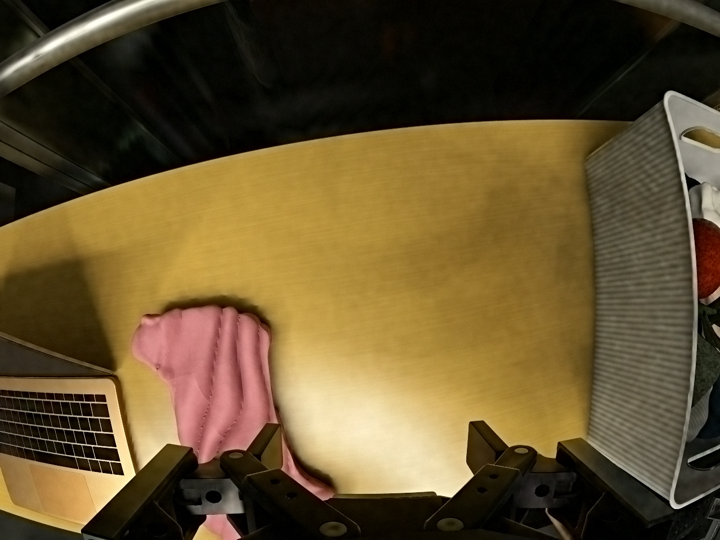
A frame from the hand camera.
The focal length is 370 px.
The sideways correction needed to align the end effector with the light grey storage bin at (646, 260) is 0.264 m to the right.
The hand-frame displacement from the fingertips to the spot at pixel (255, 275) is 0.114 m to the left, 0.088 m up and 0.195 m forward.
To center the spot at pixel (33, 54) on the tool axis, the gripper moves 0.302 m to the left and 0.276 m up.
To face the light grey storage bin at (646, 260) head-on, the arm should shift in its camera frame up.
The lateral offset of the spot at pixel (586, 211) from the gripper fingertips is 0.264 m to the right.
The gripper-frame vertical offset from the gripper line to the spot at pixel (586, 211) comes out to 0.164 m up.
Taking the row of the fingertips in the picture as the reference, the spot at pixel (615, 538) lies below it.
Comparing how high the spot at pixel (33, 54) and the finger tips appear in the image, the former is higher.
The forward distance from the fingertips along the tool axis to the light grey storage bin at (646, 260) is 0.106 m.
